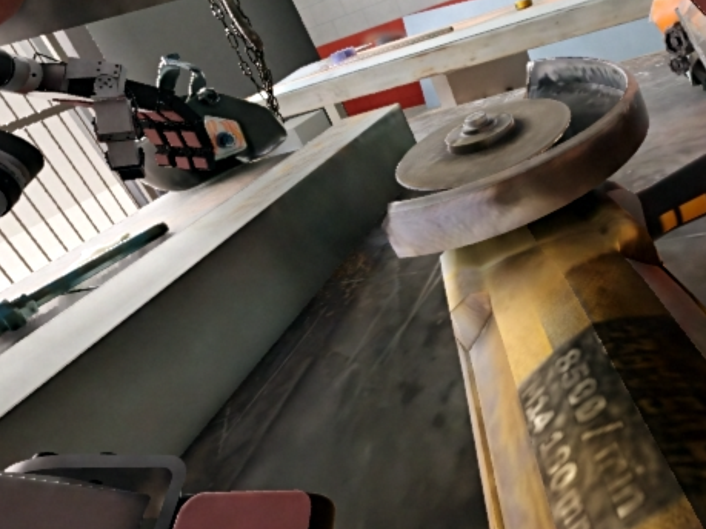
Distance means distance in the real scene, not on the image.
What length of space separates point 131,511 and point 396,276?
0.349 meters

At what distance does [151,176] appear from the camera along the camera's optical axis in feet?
3.916

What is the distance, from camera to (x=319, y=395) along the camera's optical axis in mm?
369

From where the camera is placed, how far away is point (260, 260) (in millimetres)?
447

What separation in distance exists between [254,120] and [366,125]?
703 millimetres

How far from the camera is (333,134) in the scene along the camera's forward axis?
613 mm

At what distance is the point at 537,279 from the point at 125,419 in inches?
11.27

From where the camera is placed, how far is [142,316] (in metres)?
0.379

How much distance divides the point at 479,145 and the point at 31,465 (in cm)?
20.4

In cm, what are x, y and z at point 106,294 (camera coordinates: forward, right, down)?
(43.6, -16.0, 0.5)

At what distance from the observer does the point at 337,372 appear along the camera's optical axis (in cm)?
37.8

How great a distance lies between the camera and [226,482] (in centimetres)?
35.4

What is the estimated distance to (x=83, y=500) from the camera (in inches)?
4.06

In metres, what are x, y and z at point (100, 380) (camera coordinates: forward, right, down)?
(0.363, -0.129, 0.053)
